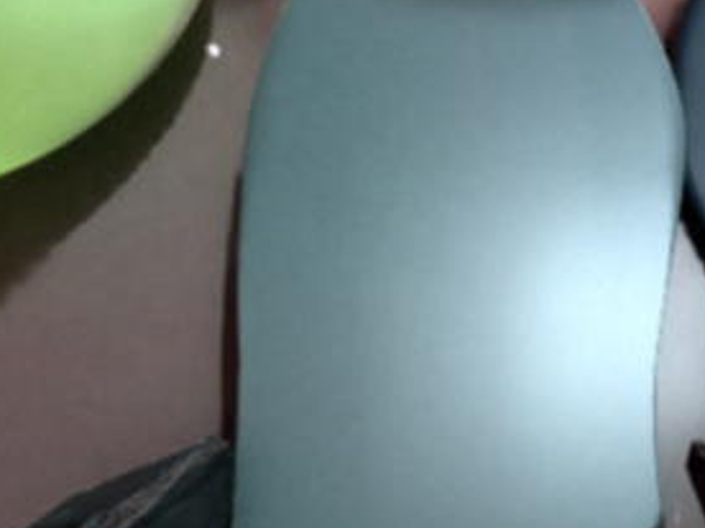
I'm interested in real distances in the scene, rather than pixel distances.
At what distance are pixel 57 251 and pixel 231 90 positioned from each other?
59mm

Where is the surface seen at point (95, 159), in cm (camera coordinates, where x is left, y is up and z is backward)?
(6.3, 2.6, -13.3)

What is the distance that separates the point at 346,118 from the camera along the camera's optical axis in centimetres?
10.0

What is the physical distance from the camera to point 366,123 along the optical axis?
0.099 m

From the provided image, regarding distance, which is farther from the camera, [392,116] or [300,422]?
[392,116]

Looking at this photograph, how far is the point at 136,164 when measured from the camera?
131 millimetres

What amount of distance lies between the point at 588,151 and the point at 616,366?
0.140 ft

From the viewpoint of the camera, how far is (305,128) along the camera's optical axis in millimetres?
100

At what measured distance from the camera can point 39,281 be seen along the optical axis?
0.121 meters

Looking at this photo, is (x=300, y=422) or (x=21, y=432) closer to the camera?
(x=300, y=422)

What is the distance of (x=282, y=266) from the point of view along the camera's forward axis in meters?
0.089

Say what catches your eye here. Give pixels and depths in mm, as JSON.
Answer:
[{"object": "dark grey insole", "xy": [535, 276], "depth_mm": 82}]

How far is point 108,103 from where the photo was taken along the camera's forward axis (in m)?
0.113

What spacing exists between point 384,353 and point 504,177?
0.136 ft

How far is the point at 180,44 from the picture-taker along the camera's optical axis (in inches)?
5.78

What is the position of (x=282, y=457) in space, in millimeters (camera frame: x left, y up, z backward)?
(10, -31, -75)

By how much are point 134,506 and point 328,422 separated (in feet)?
0.099
